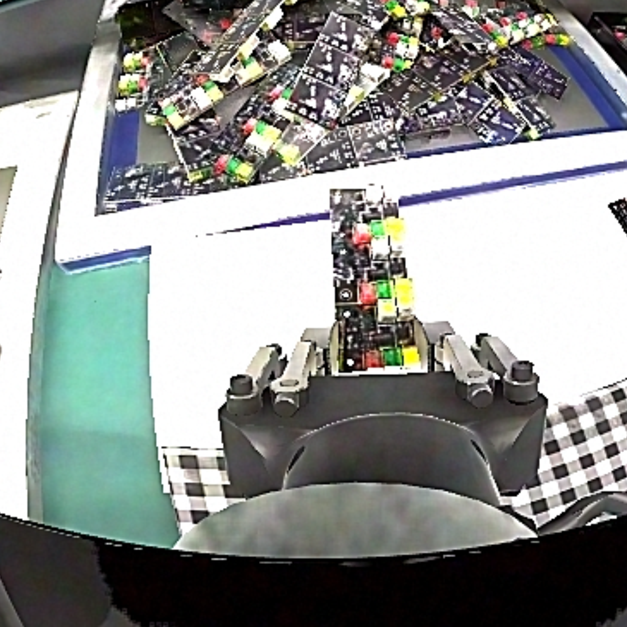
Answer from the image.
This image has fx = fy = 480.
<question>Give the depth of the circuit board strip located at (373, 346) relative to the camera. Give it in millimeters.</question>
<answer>231 mm</answer>
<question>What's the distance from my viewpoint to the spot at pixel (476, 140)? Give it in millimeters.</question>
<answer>347 mm</answer>
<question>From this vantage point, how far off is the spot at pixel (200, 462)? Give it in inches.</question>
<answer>9.7 in</answer>
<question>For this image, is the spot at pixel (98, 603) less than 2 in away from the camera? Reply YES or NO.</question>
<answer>YES</answer>
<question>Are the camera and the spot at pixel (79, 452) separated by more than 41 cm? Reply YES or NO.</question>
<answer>NO</answer>
